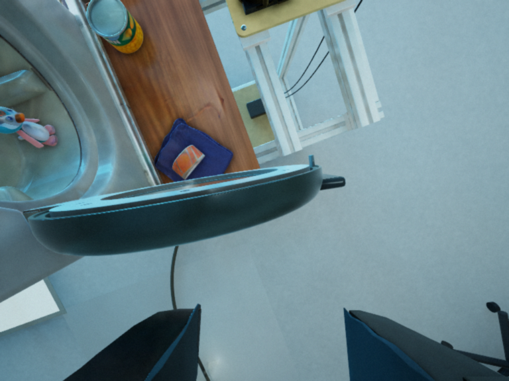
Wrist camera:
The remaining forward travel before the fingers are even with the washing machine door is 2.5 centimetres.
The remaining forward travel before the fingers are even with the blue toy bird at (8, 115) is 16.3 centimetres.
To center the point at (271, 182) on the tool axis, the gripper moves 0.3 centimetres right and 6.3 centimetres up.
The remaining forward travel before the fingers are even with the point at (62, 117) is 22.2 centimetres.
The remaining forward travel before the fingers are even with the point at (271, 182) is 3.5 centimetres.
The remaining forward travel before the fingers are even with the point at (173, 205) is 1.9 centimetres.
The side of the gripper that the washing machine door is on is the left.
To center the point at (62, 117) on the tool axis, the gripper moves 30.2 centimetres left and 20.1 centimetres up.
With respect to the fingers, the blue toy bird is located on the left.
